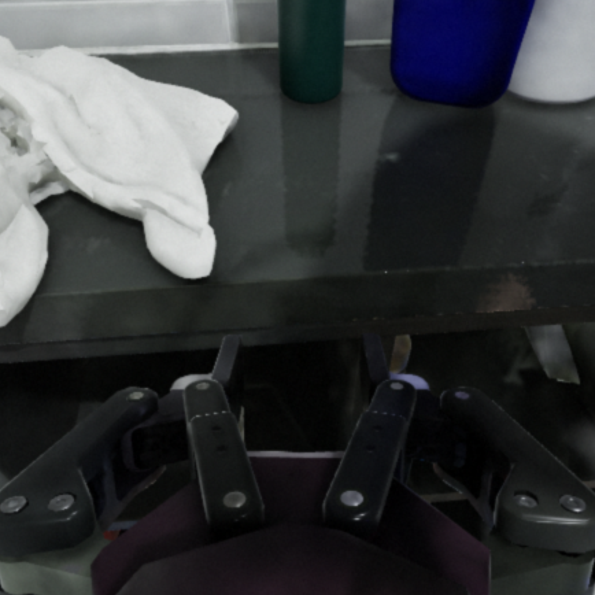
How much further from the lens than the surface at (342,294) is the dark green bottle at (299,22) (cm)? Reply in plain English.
The difference in camera distance, the dark green bottle at (299,22) minus the surface at (342,294), is 4.1 cm.
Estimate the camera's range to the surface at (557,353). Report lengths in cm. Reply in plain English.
The surface at (557,353) sits 55.1 cm from the camera.
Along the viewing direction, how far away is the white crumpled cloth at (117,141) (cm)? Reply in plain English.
The image puts the white crumpled cloth at (117,141) at a depth of 27.0 cm.
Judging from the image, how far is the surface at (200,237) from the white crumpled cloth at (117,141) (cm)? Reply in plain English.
The 3D distance between the surface at (200,237) and the white crumpled cloth at (117,141) comes to 7.1 cm.
